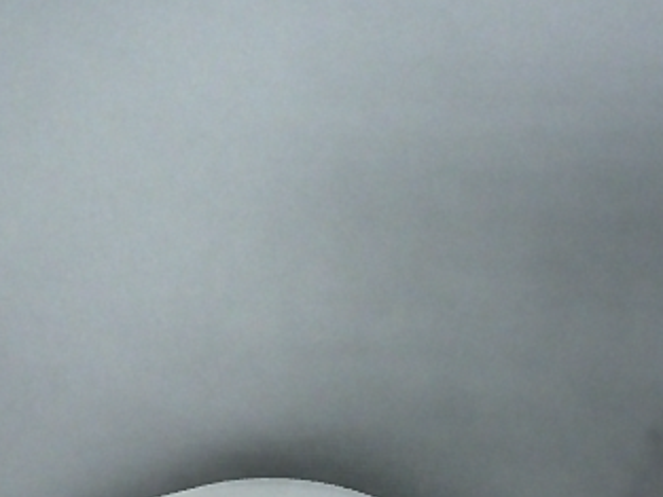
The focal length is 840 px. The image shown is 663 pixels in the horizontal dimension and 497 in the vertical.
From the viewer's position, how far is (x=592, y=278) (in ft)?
0.466

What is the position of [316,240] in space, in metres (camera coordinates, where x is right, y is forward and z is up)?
(-0.002, 0.145, 0.002)

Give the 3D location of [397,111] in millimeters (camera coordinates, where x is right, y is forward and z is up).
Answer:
(11, 142, 24)

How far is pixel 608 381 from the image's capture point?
0.143 metres

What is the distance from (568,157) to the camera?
141 millimetres

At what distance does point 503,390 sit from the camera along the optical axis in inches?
5.70

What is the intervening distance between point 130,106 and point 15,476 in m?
0.067

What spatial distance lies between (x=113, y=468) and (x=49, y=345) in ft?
0.078

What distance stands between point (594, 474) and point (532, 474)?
0.40 inches

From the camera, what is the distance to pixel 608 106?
5.49 inches

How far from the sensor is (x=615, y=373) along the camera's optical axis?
0.143 meters

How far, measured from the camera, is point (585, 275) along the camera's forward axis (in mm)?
142

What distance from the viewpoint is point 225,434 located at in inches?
5.84

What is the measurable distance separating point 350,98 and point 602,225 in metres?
0.048

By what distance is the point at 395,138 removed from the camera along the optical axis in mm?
142

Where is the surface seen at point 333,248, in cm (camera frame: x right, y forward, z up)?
(0.0, 14.4, 0.0)
